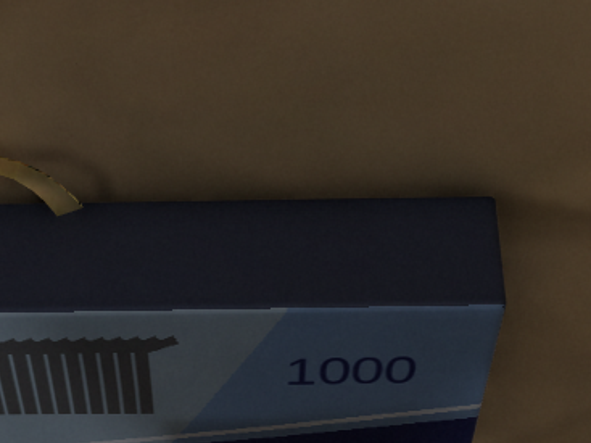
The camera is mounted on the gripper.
(1) Checking: how far is the staple box at pixel (330, 392) from my camera right now? Measure in mm. Number only.
Solution: 137
(2) What's the range from the camera to the point at (329, 50)? Measure in mm. Number only.
Solution: 121
(3) Tell me the distance from the viewpoint to the point at (355, 227). Measure in mm. Number only.
Solution: 132
(4) For this image, is the point at (292, 21) less than 200 mm away from the camera?
Solution: yes
